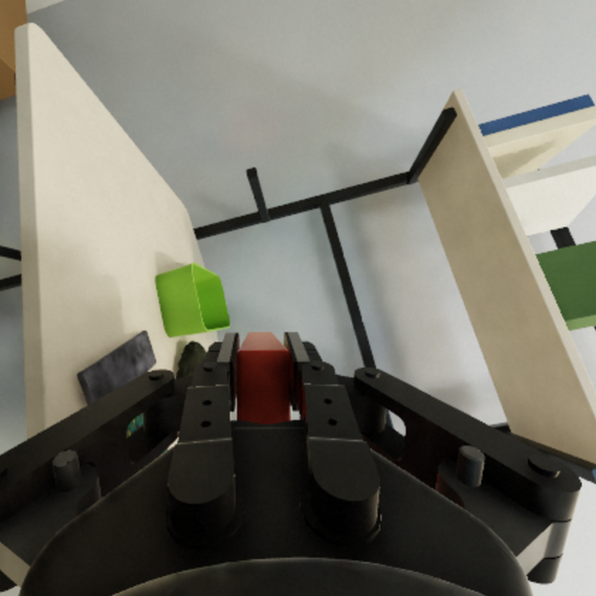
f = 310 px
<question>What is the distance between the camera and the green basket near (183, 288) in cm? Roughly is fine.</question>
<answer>39</answer>
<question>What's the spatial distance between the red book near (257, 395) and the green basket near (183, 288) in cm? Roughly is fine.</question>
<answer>30</answer>
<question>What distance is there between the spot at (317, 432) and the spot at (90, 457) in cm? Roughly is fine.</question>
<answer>6</answer>
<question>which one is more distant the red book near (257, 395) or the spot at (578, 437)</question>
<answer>spot at (578, 437)</answer>
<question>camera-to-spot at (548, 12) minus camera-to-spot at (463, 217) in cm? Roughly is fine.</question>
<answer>25</answer>
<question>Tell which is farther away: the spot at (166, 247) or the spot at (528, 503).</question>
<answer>spot at (166, 247)</answer>
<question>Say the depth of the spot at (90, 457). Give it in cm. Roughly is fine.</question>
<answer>7</answer>
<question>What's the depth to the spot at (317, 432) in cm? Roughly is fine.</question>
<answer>7</answer>
